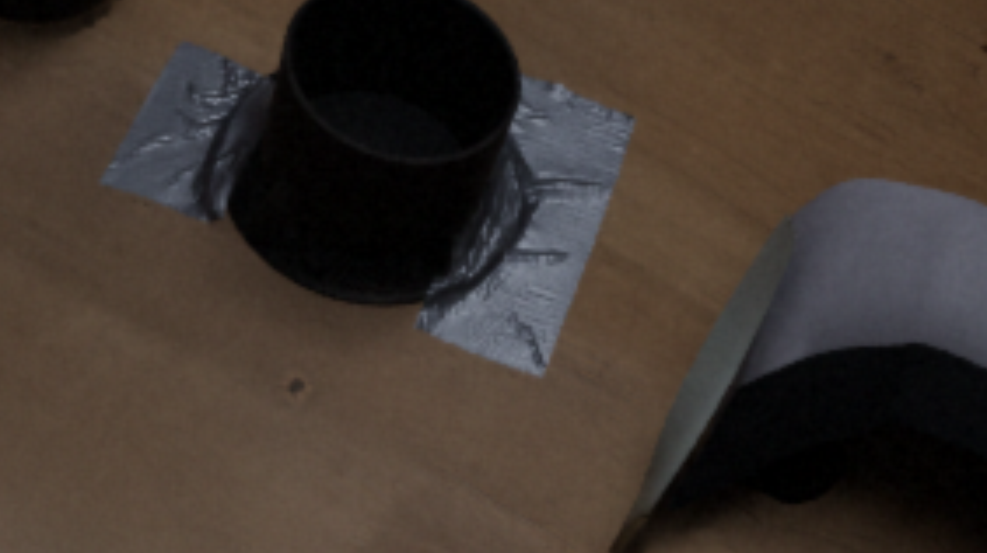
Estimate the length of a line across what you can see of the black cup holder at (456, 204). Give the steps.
True size ≈ 16.5 cm
Edge pixels: (184, 42), (591, 245)
Size in pixels = √((591 − 184)² + (245 − 42)²) = 455 px
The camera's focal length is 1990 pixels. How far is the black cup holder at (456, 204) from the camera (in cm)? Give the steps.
Distance = focal length × true size ÷ size in pixels = 1990 × 16.5 ÷ 455 = 72.2 cm
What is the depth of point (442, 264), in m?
0.686
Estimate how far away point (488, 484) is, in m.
0.658
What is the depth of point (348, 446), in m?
0.652
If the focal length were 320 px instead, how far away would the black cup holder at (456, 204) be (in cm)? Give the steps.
Distance = focal length × true size ÷ size in pixels = 320 × 16.5 ÷ 455 = 11.6 cm
